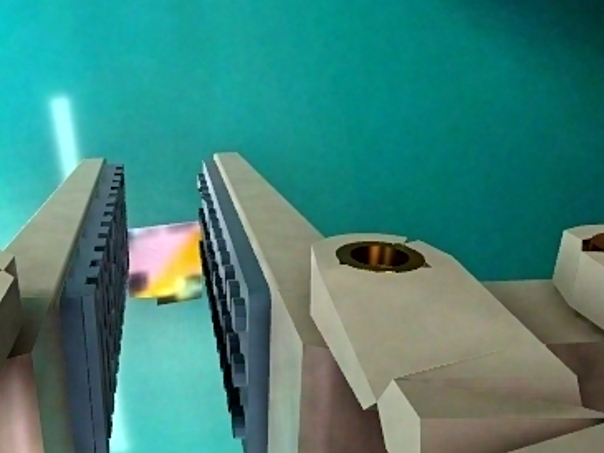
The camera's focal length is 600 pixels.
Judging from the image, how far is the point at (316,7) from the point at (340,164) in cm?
3.8
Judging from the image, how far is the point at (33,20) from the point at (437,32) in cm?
9.3
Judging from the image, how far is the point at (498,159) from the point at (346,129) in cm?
3.3
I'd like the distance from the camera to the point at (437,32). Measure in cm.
15.1
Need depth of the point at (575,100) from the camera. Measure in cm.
15.4
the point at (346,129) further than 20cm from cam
No
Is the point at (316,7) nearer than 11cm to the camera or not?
No
